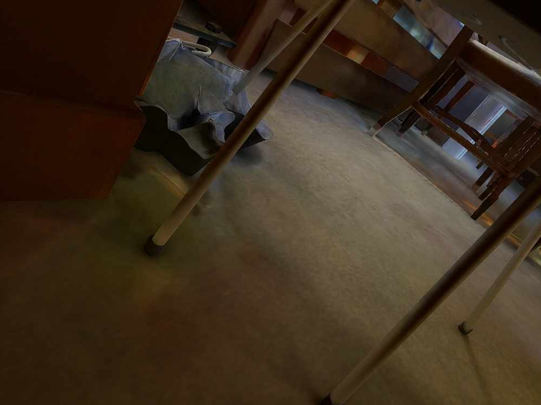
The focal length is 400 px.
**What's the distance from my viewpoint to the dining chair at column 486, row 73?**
1349 millimetres

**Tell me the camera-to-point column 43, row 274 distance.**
351 millimetres

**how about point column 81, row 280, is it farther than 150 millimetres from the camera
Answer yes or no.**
Yes

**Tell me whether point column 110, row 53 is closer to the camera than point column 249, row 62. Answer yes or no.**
Yes

